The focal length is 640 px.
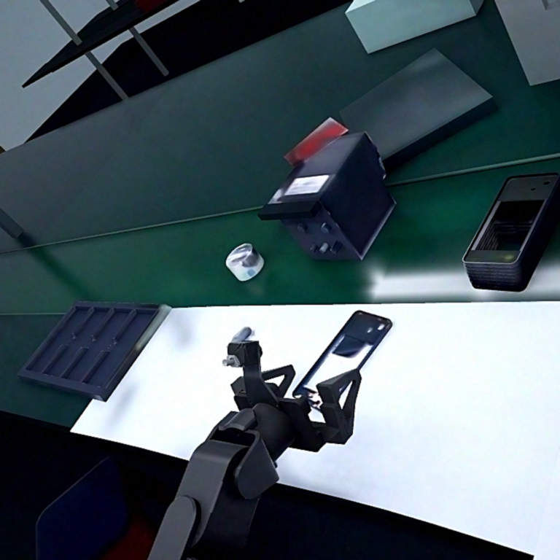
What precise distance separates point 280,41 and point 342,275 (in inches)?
53.99

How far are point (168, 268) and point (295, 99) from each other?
23.84 inches

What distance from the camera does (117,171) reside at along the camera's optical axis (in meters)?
2.217

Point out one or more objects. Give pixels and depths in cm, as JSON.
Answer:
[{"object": "dark compartment tray", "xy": [113, 332], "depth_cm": 137.7}, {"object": "flat grey slab", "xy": [415, 119], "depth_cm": 121.5}, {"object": "dark box", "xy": [317, 192], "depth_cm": 100.6}]

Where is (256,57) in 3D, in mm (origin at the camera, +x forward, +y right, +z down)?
(2211, -82, -768)

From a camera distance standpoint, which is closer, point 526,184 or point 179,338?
point 526,184

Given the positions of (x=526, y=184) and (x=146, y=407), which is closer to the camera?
(x=526, y=184)

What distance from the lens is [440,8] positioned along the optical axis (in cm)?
146.8

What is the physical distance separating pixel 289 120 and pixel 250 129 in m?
0.159

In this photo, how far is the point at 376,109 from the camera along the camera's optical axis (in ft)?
4.389

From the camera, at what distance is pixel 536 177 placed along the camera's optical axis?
871mm

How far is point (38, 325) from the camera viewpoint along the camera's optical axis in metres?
1.661

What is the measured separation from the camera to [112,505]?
4.563 ft

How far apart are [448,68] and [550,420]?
839 millimetres

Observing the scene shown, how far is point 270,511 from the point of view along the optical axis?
1.774m

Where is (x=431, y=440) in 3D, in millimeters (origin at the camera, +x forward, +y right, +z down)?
(738, 174, 184)

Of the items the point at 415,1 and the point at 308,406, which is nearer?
the point at 308,406

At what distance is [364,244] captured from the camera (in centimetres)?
106.5
